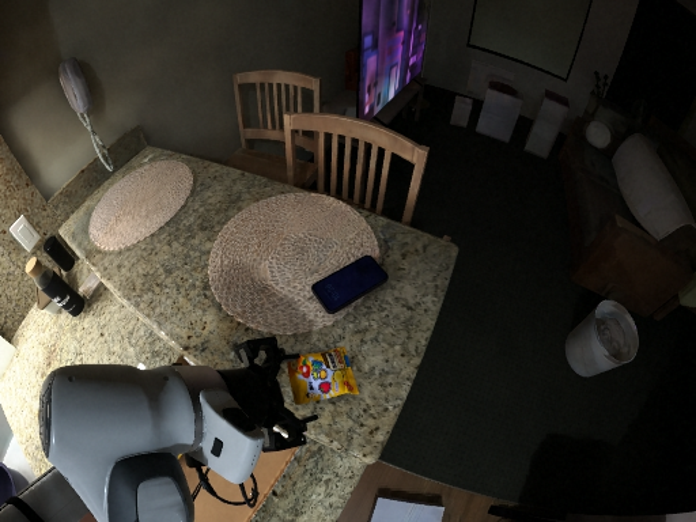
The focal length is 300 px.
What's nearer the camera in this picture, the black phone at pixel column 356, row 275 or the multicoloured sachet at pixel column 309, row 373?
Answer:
multicoloured sachet
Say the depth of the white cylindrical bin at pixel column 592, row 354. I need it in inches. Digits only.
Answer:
47
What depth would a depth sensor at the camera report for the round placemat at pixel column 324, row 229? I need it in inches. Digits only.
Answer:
27
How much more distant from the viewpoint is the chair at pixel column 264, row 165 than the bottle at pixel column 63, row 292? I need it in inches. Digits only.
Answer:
30
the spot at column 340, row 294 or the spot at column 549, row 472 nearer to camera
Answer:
spot at column 340, row 294
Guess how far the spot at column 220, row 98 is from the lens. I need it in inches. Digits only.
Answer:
48
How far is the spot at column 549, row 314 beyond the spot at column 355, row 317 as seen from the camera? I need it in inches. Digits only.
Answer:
41
